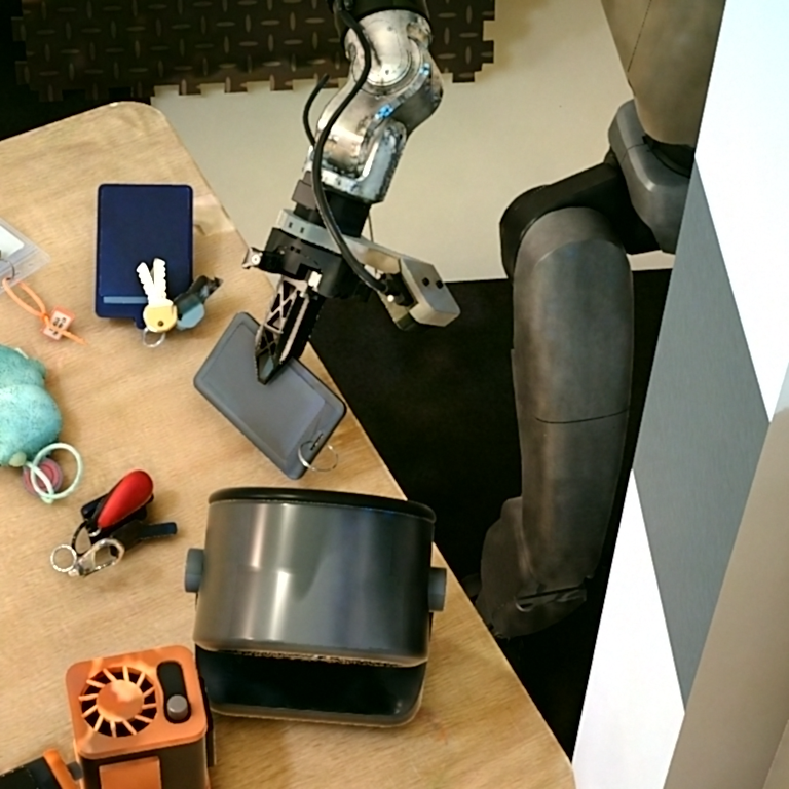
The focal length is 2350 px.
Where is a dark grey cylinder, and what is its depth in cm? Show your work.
Pixel: (277, 599)
Edges: (195, 595), (433, 614)
Apparent size = √((433 − 195)² + (614 − 595)²) = 239 px
Physical size ≈ 14.8 cm
Depth = focal length × physical size / apparent size = 2350 × 14.8 / 239 = 145.5 cm
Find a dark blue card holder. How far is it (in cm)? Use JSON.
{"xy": [139, 285], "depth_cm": 172.3}
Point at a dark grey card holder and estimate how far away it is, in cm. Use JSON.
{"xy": [299, 418], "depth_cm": 162.2}
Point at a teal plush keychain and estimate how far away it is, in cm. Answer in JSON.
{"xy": [32, 430], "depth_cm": 163.3}
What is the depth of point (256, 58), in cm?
287.5
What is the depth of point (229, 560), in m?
1.439
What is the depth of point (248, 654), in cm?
152.2
